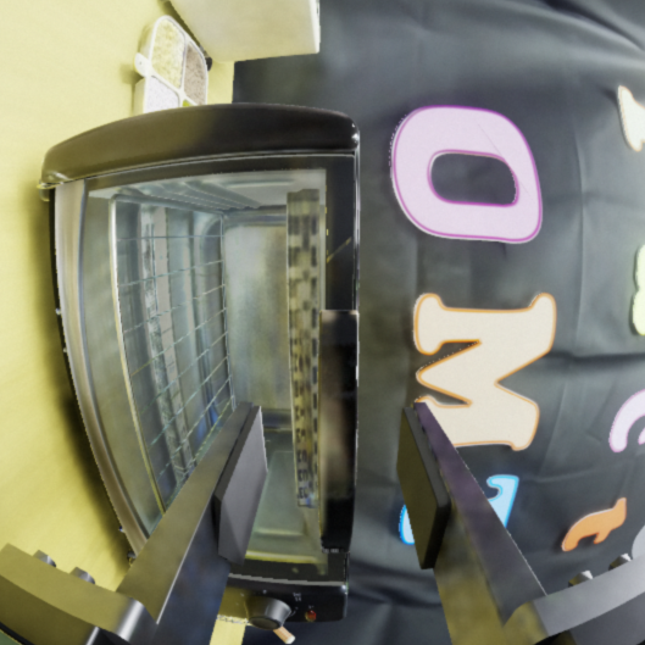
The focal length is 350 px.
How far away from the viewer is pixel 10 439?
145 millimetres

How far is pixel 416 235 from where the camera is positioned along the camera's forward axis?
0.632 m

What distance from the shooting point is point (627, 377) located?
24.84 inches

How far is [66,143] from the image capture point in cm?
13.5

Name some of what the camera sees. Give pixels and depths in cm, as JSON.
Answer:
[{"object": "small white divided tray", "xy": [140, 62], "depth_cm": 22.5}]

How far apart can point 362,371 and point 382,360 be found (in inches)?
1.94

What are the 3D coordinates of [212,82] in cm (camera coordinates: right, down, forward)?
(-17.7, -37.5, 44.1)

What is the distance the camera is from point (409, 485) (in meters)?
0.082

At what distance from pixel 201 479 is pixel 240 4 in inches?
17.21

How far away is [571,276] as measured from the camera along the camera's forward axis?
577 millimetres

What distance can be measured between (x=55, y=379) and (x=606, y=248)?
0.926 meters

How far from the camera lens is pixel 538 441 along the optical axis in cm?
67.8

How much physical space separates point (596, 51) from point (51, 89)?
107.7 cm

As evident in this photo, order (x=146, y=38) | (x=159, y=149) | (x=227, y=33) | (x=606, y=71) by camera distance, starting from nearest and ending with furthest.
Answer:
(x=159, y=149), (x=146, y=38), (x=227, y=33), (x=606, y=71)

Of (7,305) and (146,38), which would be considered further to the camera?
(146,38)

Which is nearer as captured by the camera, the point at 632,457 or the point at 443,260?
the point at 443,260

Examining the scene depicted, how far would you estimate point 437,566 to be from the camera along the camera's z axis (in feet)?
0.199

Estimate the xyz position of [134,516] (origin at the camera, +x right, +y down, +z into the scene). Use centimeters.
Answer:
(-13.3, 13.8, 19.7)
